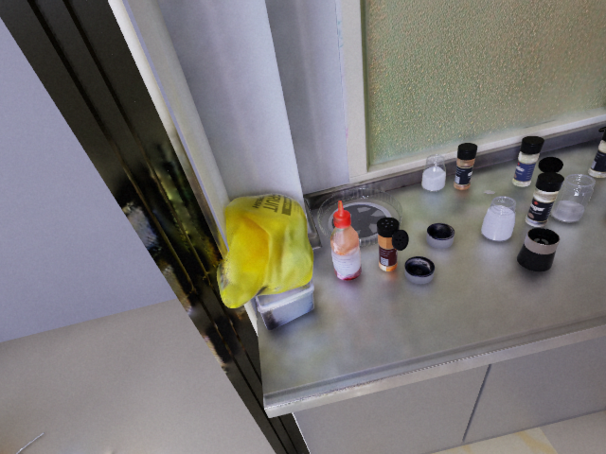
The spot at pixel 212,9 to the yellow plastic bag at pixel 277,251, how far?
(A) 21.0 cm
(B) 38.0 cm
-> (B)
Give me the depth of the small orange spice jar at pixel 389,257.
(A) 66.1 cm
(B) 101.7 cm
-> (A)
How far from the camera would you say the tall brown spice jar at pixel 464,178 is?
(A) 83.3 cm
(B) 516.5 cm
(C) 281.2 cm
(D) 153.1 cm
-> (A)
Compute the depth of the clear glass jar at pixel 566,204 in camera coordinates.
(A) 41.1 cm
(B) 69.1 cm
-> (B)
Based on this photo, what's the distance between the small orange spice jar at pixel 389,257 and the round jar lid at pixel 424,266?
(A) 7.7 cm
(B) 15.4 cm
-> (A)
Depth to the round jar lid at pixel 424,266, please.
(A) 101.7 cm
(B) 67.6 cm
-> (B)
